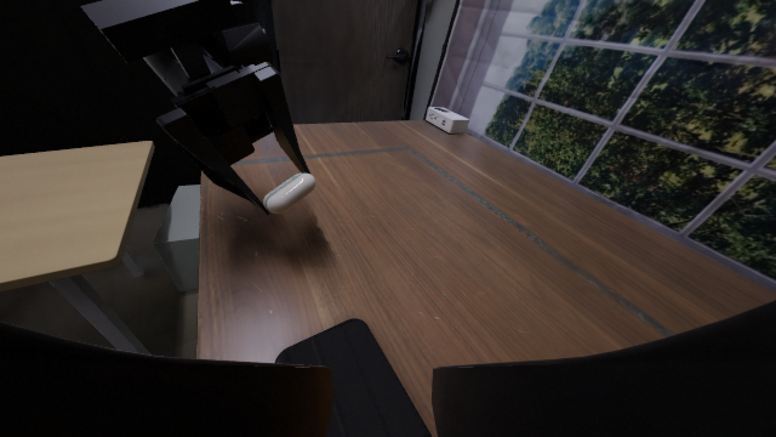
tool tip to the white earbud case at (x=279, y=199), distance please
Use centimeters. Approx. 23.3 centimeters
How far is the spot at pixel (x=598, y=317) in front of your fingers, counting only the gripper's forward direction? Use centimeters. Approx. 22.3 centimeters
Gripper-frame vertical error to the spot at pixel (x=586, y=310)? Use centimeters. 11.7 centimeters down
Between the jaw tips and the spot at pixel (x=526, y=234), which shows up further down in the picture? The jaw tips
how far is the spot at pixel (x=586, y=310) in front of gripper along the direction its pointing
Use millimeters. Approx. 231 millimeters
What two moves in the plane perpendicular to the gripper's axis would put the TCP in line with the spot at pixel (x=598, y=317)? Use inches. 10.2 inches to the right, 4.8 inches down
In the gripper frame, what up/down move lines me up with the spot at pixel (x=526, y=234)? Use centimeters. 5.5 centimeters down
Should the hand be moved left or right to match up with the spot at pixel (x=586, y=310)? Right
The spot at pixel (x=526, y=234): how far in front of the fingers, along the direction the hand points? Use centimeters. Approx. 35.9 centimeters
